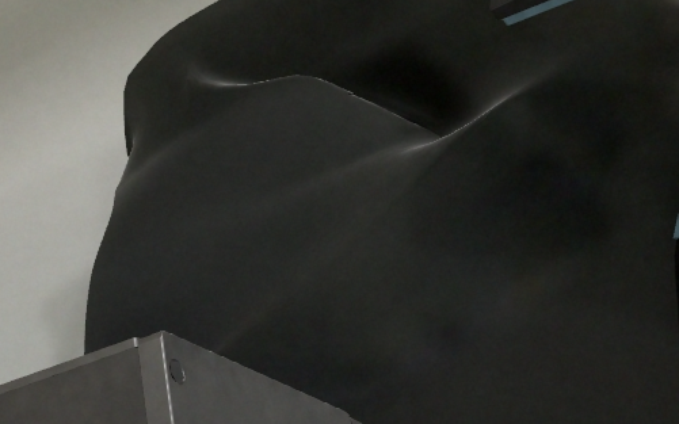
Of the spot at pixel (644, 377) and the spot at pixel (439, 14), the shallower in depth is the spot at pixel (644, 377).
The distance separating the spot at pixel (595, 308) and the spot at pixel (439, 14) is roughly 15 centimeters.
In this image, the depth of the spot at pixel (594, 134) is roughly 86 centimeters.
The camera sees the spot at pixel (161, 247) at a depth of 88 centimeters.
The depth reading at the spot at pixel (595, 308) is 82 centimeters.
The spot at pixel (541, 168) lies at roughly 86 centimeters from the camera.
